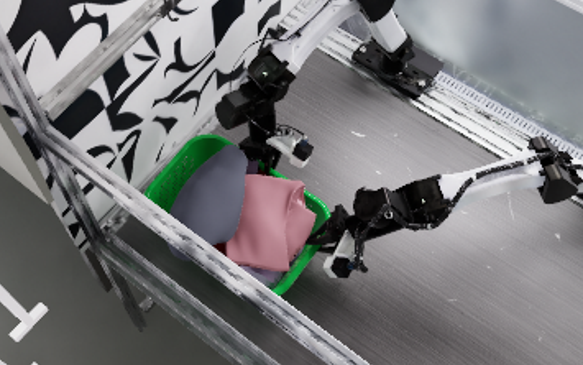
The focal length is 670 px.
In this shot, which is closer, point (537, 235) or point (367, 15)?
point (367, 15)

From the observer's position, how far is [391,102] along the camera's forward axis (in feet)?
5.545

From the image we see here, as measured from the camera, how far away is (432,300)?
56.99 inches

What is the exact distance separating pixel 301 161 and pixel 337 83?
0.394 m

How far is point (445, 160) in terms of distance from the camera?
5.306 ft

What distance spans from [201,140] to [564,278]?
84.1 centimetres

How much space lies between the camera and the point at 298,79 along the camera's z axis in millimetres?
1710

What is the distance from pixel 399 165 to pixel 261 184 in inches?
15.07

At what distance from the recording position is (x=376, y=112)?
1673mm

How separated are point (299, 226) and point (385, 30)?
0.463 meters

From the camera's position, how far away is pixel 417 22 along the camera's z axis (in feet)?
5.958

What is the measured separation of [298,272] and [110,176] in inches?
17.97

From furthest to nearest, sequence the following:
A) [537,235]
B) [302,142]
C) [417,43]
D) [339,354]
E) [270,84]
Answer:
[417,43] → [537,235] → [302,142] → [270,84] → [339,354]

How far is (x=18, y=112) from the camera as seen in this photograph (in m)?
1.075

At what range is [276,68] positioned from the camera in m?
1.305

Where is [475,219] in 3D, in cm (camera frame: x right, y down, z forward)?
(41.1, 8.4, 154.6)

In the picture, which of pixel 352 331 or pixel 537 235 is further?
pixel 537 235

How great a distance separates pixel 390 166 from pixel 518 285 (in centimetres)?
38.2

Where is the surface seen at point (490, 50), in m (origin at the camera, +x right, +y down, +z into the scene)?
(0.505, -0.337, 1.781)

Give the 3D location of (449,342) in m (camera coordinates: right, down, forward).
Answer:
(0.323, 0.330, 1.405)

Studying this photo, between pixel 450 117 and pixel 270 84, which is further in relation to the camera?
pixel 450 117

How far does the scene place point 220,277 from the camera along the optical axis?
1013 mm

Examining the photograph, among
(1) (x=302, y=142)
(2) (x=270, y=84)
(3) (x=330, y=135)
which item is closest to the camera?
(2) (x=270, y=84)
